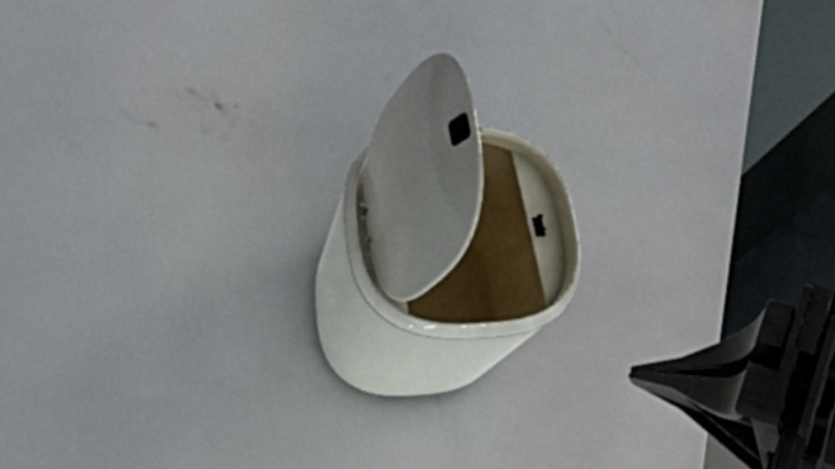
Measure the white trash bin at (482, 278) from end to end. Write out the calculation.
True span ≈ 18.6 cm
Edge pixels: (322, 348), (535, 144)
Span in pixels = √((535 - 322)² + (348 - 144)²) = 295 px
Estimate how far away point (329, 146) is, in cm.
77.7
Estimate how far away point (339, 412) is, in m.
0.68
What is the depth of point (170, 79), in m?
0.77
